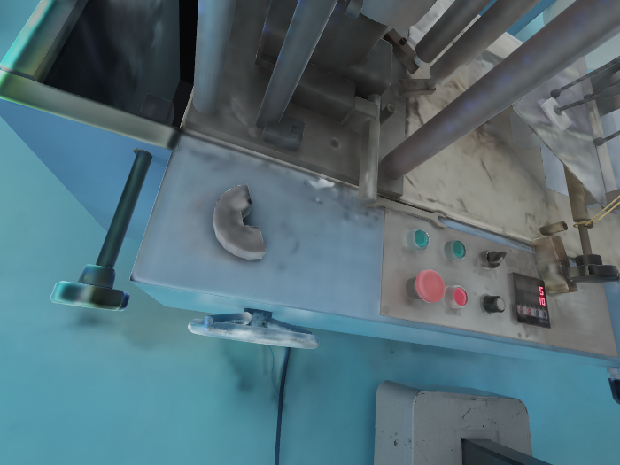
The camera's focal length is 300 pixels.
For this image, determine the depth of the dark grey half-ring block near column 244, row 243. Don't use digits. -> Two hundred eighty-seven millimetres.
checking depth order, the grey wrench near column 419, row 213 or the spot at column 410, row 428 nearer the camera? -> The grey wrench near column 419, row 213.
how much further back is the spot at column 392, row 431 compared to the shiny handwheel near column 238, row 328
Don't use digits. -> Six hundred two millimetres.
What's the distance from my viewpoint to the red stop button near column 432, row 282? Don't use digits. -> Three hundred sixty millimetres.
